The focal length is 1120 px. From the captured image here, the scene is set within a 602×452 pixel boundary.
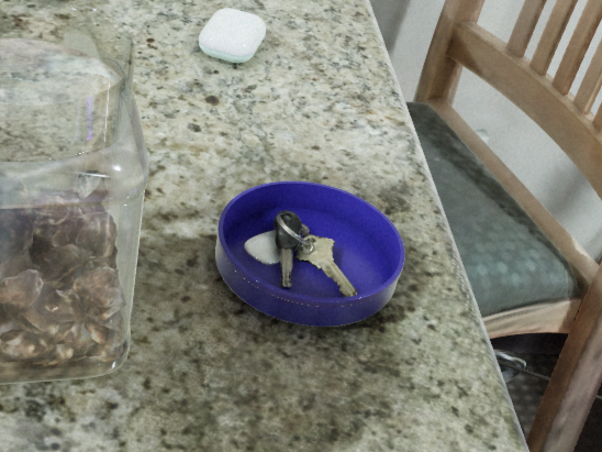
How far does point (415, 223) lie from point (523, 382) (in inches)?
55.09

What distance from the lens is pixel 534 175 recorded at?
1.89 meters

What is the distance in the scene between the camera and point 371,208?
71.7 centimetres

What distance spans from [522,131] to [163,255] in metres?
1.24

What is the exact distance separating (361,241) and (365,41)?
277 mm

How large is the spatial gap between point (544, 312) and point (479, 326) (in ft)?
2.21

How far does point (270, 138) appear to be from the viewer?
0.80 metres

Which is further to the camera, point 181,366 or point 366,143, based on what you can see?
point 366,143

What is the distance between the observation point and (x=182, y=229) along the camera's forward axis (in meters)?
0.70

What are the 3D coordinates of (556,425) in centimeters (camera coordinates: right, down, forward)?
(32.9, 25.6, 144.9)

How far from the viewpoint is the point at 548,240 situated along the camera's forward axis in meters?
1.36

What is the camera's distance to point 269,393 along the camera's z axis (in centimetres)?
60.6

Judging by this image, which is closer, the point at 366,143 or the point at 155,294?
the point at 155,294

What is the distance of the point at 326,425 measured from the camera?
59.5 cm

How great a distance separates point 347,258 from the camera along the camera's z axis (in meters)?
0.70

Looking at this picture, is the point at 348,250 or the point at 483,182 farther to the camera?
the point at 483,182

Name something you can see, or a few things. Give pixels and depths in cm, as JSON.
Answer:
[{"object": "wooden chair", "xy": [552, 282], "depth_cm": 132.2}, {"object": "white case", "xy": [216, 40], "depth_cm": 86.2}, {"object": "keys", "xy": [291, 238], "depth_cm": 69.4}]

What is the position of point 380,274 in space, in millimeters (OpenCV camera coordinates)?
(50, 30, 698)
